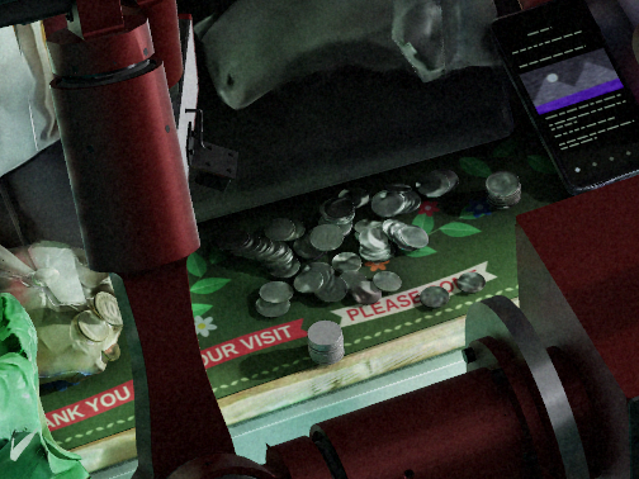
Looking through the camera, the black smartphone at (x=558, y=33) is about 437 cm away.
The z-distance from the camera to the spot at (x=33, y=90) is 430 cm.
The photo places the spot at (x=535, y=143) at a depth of 435 cm.
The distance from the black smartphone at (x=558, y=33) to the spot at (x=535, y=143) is 9 cm.
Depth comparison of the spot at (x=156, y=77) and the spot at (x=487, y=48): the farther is the spot at (x=487, y=48).
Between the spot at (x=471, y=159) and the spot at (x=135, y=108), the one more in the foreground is the spot at (x=135, y=108).
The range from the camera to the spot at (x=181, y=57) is 407 cm.
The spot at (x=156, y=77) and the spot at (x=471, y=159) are 70 cm apart.
